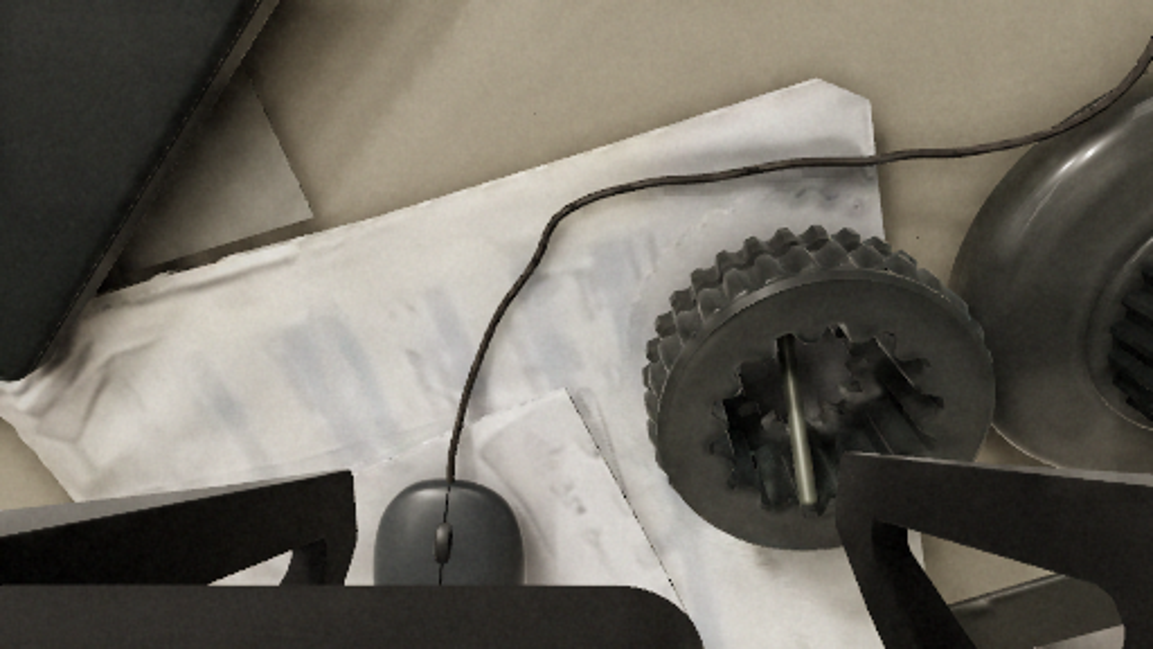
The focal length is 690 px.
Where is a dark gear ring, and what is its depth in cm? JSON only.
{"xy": [742, 309], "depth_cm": 18.0}
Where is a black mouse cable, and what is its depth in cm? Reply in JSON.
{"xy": [561, 212], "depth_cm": 20.5}
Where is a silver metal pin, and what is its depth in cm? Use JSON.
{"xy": [791, 368], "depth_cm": 20.9}
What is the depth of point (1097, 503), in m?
0.065
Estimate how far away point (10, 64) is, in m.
0.181
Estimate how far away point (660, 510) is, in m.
0.255
